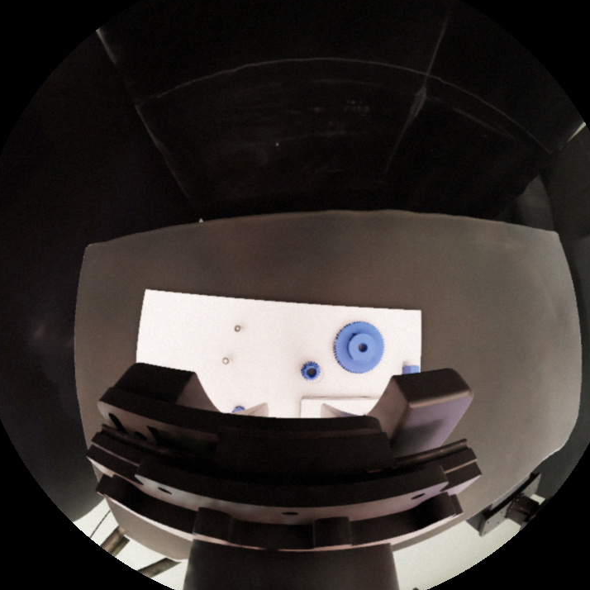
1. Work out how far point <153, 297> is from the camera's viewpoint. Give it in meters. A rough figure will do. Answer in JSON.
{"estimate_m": 0.27}
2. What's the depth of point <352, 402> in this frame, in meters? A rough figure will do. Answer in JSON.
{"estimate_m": 0.23}
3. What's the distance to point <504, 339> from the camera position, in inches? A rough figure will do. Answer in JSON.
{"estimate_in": 10}
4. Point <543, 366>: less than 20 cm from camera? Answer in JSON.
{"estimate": false}
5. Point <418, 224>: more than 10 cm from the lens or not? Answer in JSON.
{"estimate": true}
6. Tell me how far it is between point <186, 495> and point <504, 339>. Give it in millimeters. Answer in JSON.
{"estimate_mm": 447}
